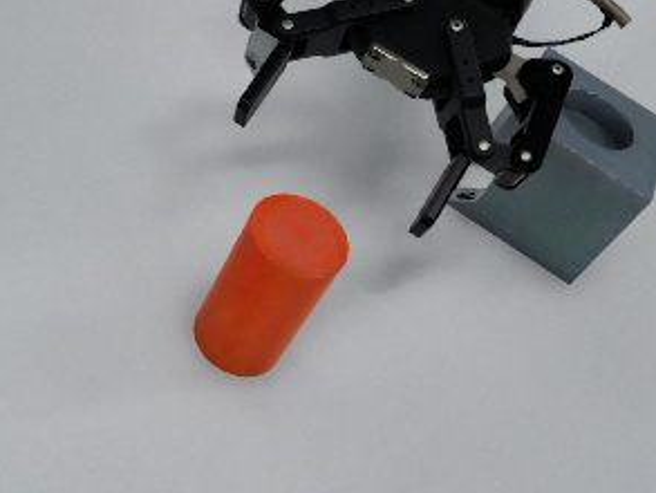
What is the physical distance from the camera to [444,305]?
0.529 m

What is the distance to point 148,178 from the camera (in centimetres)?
49.8

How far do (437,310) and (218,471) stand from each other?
0.170 meters

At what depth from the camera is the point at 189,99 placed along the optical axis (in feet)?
1.804

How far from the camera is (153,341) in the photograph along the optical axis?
1.428 ft

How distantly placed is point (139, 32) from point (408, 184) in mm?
190

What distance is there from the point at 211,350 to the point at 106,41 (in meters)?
0.221

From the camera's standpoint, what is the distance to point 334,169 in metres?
0.564

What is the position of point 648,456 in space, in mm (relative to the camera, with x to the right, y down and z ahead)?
(169, 111, 520)

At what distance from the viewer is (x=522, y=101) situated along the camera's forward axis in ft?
1.464

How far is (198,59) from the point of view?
0.577 metres

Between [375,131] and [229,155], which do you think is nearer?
[229,155]

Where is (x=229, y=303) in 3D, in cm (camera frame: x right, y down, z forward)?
(-4.3, 2.5, 41.4)

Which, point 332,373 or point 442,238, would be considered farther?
point 442,238

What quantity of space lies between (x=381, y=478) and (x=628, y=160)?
237 mm

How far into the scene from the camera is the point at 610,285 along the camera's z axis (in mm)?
600

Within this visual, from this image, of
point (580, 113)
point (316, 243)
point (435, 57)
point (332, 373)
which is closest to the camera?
point (316, 243)

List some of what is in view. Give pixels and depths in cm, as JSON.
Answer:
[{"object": "orange cylinder", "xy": [251, 328], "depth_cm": 41.5}]
